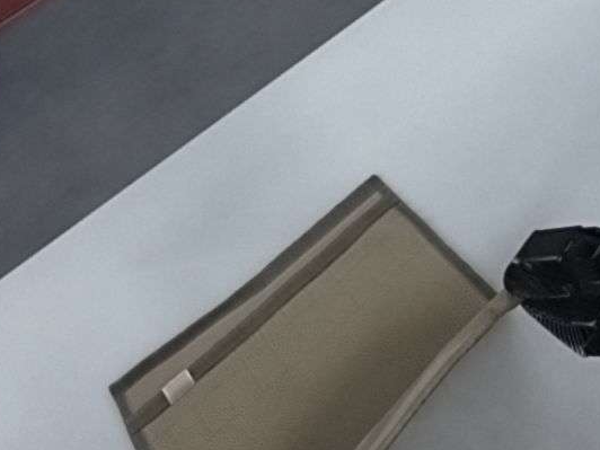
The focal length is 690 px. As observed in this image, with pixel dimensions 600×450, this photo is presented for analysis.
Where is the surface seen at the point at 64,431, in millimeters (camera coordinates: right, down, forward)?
(-214, 186, 722)

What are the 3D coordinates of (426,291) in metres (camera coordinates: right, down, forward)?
(0.121, 0.060, 0.653)

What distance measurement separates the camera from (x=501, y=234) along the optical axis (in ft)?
2.151

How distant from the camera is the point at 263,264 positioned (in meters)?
0.723

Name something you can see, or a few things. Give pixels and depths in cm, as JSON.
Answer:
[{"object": "tan cloth", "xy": [399, 321], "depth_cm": 65.1}]

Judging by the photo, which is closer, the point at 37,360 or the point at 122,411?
the point at 122,411

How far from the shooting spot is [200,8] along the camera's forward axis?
2.010 meters

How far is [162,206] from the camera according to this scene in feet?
2.578

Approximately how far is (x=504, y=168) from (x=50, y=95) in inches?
66.02

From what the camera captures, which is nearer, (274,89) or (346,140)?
(346,140)

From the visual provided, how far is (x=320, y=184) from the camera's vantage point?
736 millimetres

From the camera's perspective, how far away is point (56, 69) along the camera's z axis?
6.837 ft

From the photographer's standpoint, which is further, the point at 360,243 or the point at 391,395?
the point at 360,243

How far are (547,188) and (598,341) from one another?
1.045ft

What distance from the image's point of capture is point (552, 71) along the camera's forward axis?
70.1 centimetres

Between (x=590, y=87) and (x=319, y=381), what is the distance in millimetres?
401

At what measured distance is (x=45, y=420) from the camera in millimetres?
733

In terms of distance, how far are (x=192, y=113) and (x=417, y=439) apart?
1392mm
